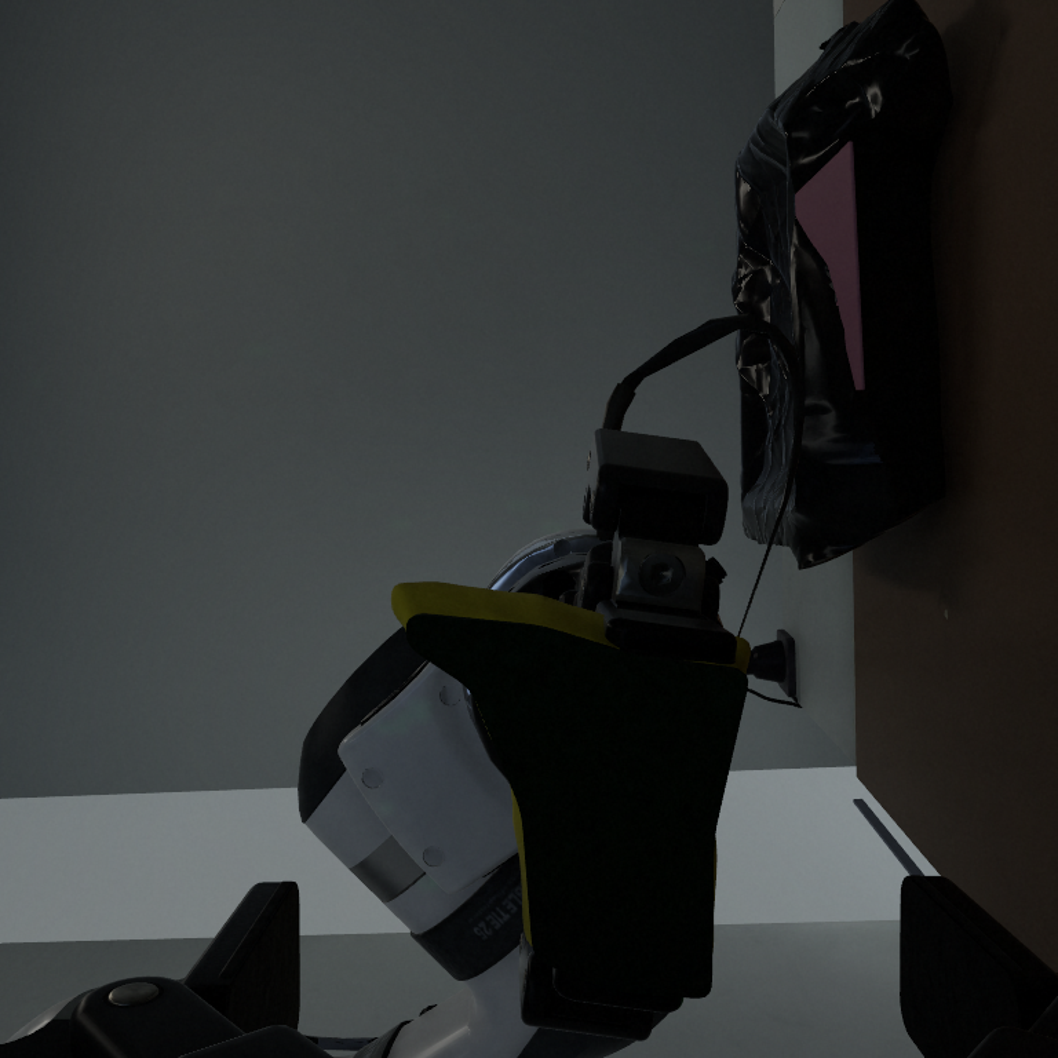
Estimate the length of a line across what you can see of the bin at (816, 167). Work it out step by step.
Actual size: about 35.5 cm
Opposite edges: (835, 557), (845, 27)
Size in the image = sqrt((845 - 835)^2 + (557 - 27)^2) = 530 px
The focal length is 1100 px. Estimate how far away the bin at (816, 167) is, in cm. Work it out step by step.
Distance from the camera = focal length * actual size / size in the image = 1100 * 35.5 / 530 = 73.7 cm
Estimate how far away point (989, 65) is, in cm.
66.7
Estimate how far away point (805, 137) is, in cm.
74.5
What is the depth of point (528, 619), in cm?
18.1
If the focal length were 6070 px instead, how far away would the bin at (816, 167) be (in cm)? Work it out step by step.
Distance from the camera = focal length * actual size / size in the image = 6070 * 35.5 / 530 = 406.6 cm
